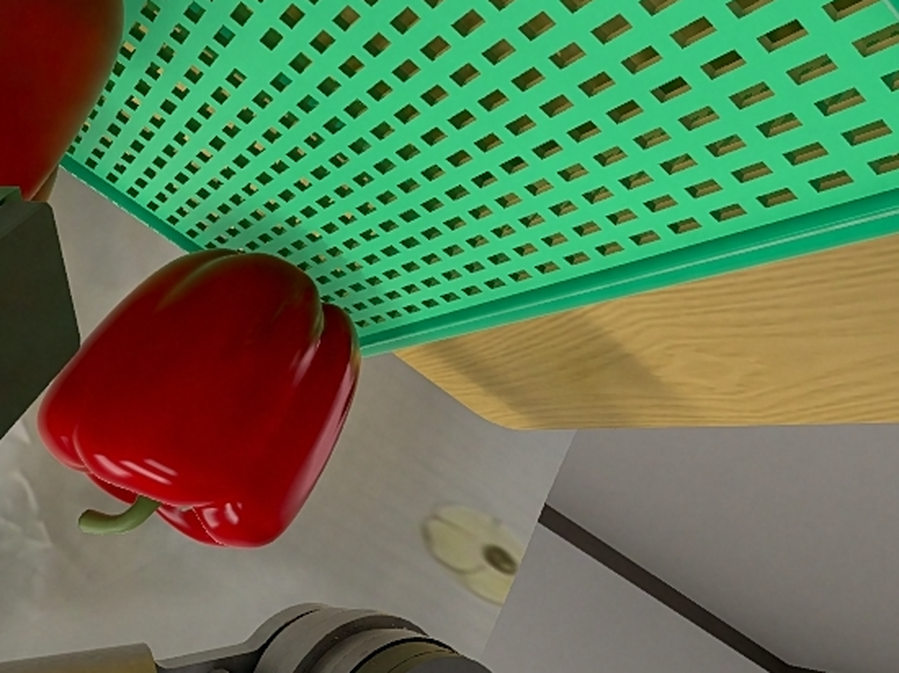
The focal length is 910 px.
Q1. How wide does the red pepper located at column 277, row 371 measure? Spell it out.
A1. seven centimetres

Q2. Range to the red pepper located at column 277, row 371? Spell it out.
A2. twenty-four centimetres

